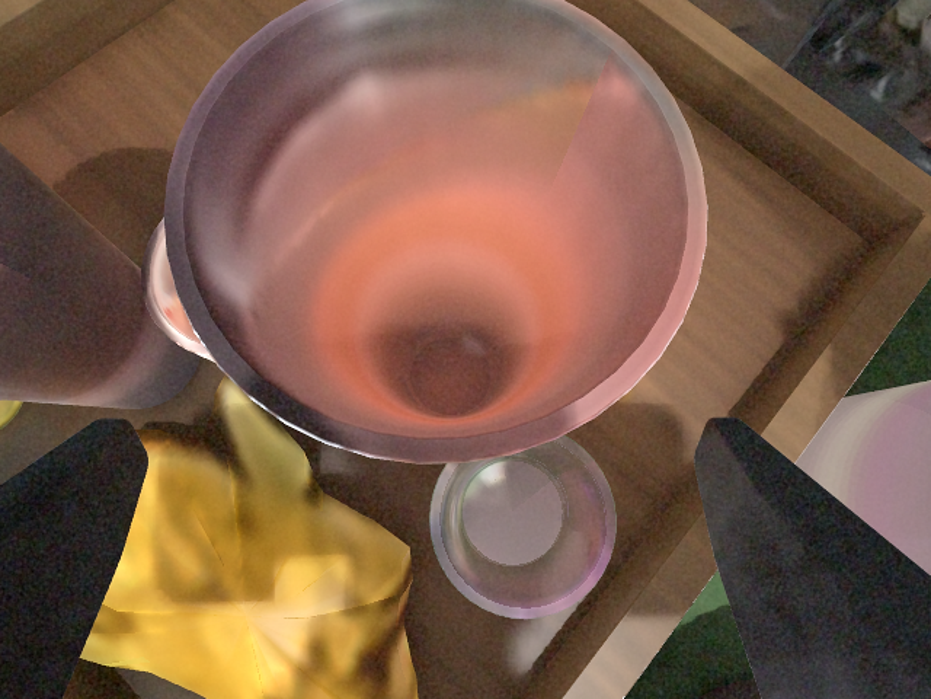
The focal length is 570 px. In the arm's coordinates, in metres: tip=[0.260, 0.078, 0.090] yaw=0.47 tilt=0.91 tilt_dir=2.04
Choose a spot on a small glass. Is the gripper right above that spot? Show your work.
Small glass: pixel (515, 558)
Where the gripper would land: (429, 449)
Gap right in the image ≈ 0.028 m
Gap up in the image ≈ -0.036 m
Image right, in the arm's axes = (cos(yaw), sin(yaw)) = (cos(0.47), sin(0.47)) = (0.892, 0.453)
Image up, in the arm's axes = (-sin(yaw), cos(yaw)) = (-0.453, 0.892)
Move = gap right × image right + gap up × image up = 0.028 × (0.892, 0.453) + (-0.036) × (-0.453, 0.892) = (0.041, -0.019) m
Goal = tip + move = (0.260, 0.078) + (0.041, -0.019) = (0.301, 0.059) m
Distance to move = √(0.041² + (-0.019)²) = 0.045 m
Lined up (within 0.02 m)? 0.045 ≥ 0.02, so no
